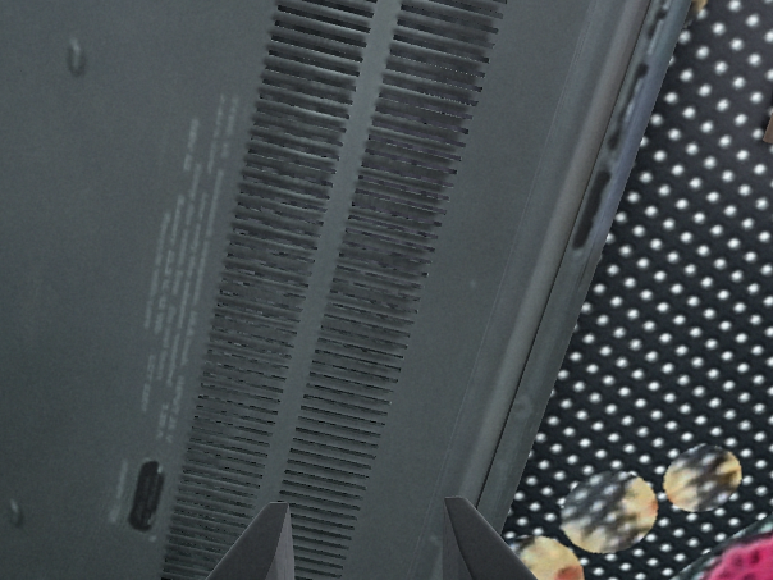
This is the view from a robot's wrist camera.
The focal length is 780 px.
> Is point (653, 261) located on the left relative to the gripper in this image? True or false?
false
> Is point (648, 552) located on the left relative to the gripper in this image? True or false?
false
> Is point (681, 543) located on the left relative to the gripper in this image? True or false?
false
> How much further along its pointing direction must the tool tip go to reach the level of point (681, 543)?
About 9 cm.
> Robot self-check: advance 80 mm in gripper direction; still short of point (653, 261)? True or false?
true
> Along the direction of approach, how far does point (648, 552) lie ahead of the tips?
Point (648, 552) is 9 cm ahead.
